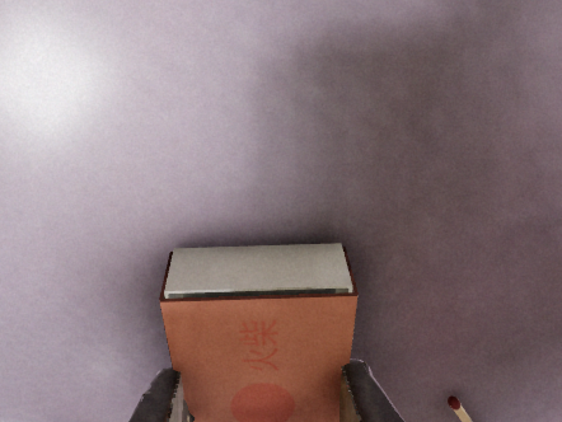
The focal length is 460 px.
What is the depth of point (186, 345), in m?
0.087
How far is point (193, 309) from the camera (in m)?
0.082
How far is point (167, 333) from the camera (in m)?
0.085
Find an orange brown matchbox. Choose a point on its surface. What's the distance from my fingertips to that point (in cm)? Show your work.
Where the fingertips would meet: pixel (262, 383), depth: about 9.6 cm
Orange brown matchbox: pixel (226, 306), depth: about 8.2 cm
Forward = object depth - fingertip depth = 8.2 - 9.6 = -1.4 cm
Right of the fingertips: about -0.6 cm
Down from the fingertips: about -2.0 cm
Straight-line distance = sqrt(forward^2 + right^2 + down^2) = sqrt((-1.4)^2 + (-0.6)^2 + (-2.0)^2) = 2.5 cm
